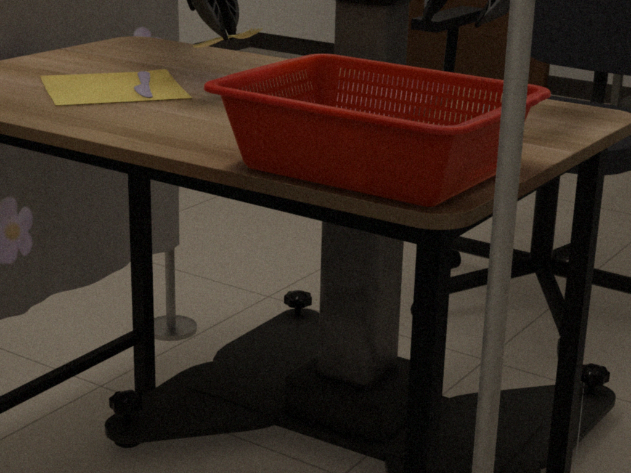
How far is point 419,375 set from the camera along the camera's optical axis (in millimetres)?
1359

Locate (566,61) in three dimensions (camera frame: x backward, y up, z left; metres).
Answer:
(-2.888, 0.434, -0.624)

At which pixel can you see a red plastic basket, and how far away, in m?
(374, 163), 1.282 m

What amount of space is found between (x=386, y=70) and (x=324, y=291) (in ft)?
2.438

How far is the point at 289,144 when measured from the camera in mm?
1337

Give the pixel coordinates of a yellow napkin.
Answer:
(94, 86)

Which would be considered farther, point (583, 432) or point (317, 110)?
point (583, 432)

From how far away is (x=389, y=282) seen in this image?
214.8 centimetres

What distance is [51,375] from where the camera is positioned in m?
2.134

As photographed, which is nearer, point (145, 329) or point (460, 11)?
point (145, 329)

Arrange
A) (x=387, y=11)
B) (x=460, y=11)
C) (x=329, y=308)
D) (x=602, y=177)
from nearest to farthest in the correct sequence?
(x=602, y=177), (x=387, y=11), (x=329, y=308), (x=460, y=11)

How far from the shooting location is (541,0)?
9.525ft

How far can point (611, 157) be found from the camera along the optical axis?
8.178 feet

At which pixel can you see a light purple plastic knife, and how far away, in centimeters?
(138, 89), 175.1 centimeters

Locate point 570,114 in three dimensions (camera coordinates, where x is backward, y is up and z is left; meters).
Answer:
(-1.691, 0.177, -0.371)

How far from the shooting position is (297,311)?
2673 millimetres

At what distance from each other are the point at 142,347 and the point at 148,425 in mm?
202

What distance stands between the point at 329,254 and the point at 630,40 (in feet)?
3.646

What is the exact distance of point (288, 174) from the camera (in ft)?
4.479

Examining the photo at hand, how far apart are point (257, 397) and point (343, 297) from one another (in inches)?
12.14
